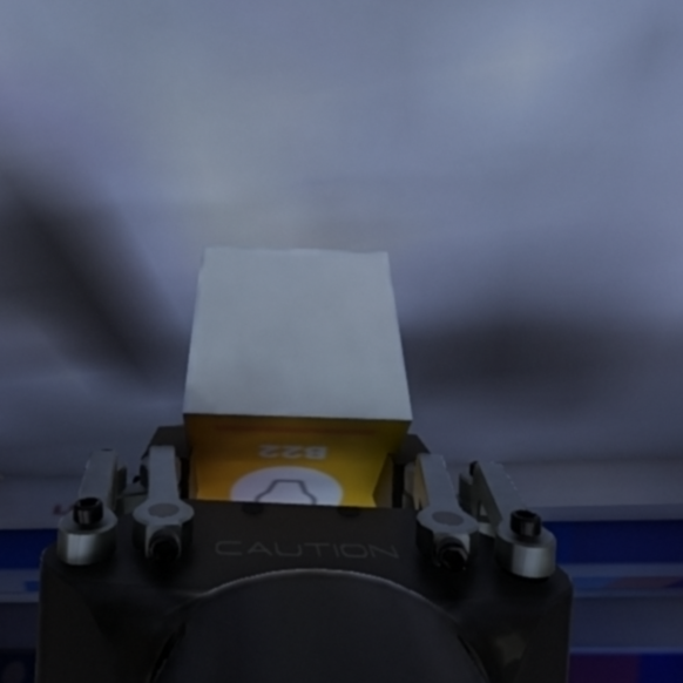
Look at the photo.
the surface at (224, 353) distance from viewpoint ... 17.4 cm
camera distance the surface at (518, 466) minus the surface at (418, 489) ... 30.0 cm
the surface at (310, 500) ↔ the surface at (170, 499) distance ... 9.0 cm
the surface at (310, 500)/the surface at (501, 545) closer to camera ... The surface at (501, 545)
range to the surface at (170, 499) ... 12.5 cm
